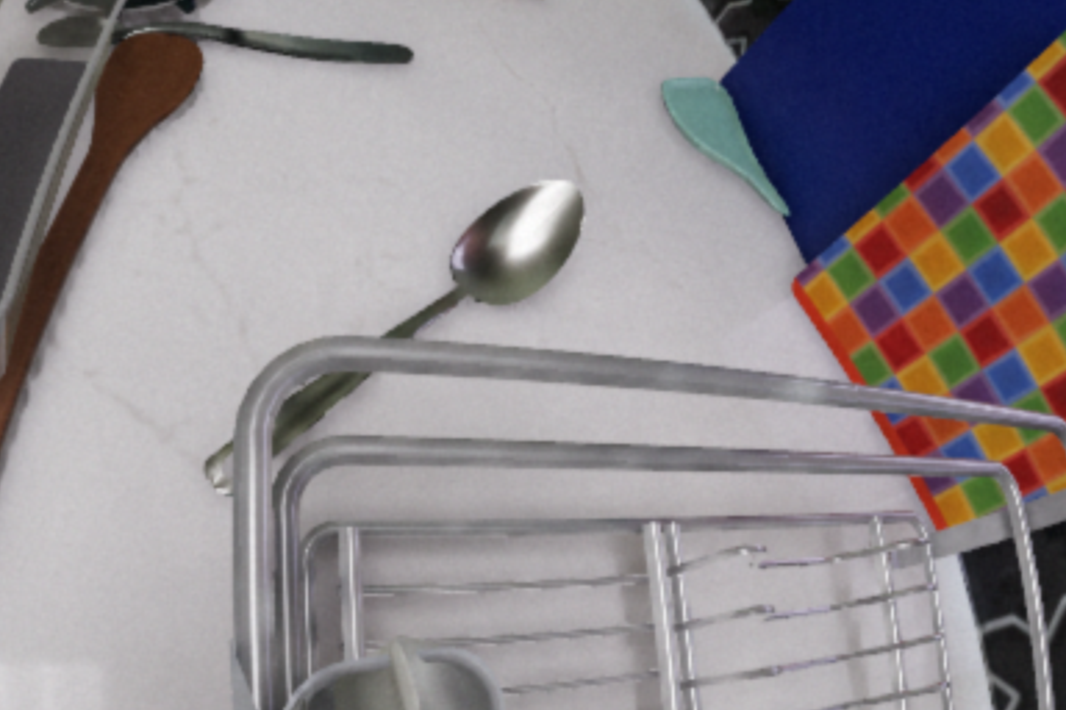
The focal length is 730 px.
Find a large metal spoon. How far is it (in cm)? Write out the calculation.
Pixel: (498, 250)
Edge pixels: (458, 241), (518, 302)
Apparent size = √((518 - 458)² + (302 - 241)²) = 86 px
Actual size ≈ 4.4 cm
Depth = focal length × actual size / apparent size = 730 × 4.4 / 86 = 37.3 cm
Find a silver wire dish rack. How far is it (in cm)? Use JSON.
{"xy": [262, 572], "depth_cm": 14.4}
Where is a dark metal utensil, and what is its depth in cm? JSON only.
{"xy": [270, 42], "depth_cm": 38.1}
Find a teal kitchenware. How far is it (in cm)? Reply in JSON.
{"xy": [703, 128], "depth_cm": 51.4}
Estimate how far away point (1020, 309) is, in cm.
33.3
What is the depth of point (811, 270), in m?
0.45
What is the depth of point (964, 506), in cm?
40.1
